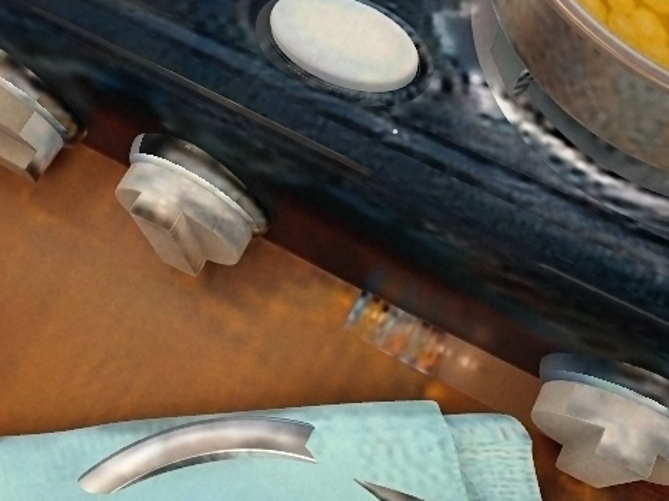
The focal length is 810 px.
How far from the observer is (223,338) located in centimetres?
17.7

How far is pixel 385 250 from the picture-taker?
0.15m

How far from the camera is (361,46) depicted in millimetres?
150

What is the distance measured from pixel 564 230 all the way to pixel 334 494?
0.210ft

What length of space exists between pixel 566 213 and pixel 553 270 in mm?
11

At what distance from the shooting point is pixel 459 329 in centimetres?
16.9

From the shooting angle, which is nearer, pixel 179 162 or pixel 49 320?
pixel 179 162

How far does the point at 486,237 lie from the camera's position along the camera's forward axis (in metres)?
0.14

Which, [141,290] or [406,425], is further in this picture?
[141,290]

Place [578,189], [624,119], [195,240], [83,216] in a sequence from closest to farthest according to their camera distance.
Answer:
[624,119] < [578,189] < [195,240] < [83,216]

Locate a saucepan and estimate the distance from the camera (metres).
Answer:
(619, 104), 0.119 metres

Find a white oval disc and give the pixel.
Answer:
[377,54]

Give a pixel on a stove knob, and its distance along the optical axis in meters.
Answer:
[631,447], 0.138 meters

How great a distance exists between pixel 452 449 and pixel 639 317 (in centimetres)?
4.0

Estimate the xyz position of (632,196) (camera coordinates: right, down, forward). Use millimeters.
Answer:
(52, -9, 142)

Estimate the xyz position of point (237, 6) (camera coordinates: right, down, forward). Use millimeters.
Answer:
(-19, -48, 158)

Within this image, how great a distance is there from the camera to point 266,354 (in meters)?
0.18

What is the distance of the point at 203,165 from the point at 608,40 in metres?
0.08

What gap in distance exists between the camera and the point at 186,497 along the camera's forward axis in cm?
15.0

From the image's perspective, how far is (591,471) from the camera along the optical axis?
0.496ft
